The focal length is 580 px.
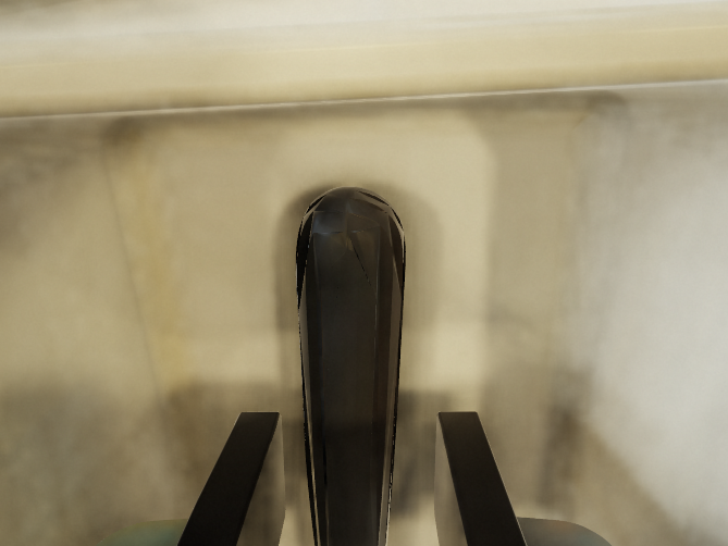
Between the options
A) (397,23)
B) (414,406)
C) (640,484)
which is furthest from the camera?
(414,406)

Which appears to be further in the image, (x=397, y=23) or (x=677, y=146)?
(x=677, y=146)

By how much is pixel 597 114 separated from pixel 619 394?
1.74 inches

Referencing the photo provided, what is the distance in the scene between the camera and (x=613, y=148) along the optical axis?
3.44 inches

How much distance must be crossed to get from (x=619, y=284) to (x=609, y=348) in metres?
0.012

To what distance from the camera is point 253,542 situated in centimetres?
7.7

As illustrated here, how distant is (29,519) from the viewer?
0.240 ft

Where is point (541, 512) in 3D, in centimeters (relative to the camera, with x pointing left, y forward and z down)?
(-3.8, 12.1, 5.1)

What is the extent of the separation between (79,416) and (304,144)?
2.04 inches

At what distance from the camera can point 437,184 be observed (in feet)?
0.306

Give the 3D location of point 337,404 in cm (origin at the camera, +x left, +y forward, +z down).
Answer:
(0.4, 9.3, 2.1)

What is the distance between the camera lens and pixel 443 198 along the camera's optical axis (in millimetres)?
94

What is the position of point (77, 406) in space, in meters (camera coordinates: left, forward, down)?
(0.041, 0.082, 0.019)

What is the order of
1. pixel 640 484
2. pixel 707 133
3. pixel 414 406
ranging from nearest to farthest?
1. pixel 707 133
2. pixel 640 484
3. pixel 414 406

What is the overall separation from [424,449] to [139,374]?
2.20 inches

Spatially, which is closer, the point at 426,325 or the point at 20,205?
the point at 20,205

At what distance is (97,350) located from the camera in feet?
0.284

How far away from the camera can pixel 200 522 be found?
0.236 feet

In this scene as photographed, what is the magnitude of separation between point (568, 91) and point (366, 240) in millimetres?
36

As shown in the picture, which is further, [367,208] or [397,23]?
[367,208]

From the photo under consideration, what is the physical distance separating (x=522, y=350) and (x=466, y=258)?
0.071ft

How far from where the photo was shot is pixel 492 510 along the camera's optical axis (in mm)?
73

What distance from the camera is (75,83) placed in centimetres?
4.5
